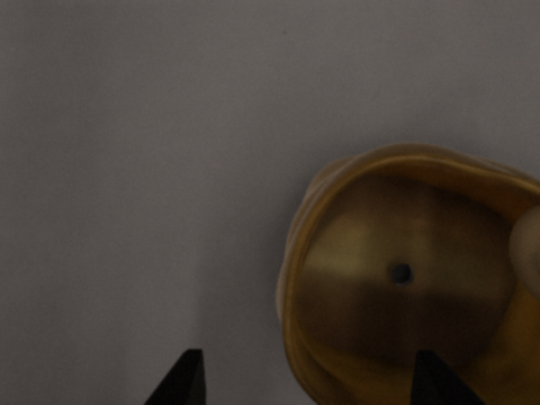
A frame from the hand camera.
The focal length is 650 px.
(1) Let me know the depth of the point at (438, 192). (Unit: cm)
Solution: 21.0 cm
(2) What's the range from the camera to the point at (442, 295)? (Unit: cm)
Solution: 21.0 cm
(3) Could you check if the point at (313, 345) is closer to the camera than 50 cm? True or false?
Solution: true
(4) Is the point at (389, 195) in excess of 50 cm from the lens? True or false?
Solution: false
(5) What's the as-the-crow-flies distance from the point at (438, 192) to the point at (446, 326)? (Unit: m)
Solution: 0.043 m
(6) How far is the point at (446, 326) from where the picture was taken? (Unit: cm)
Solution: 21.1 cm
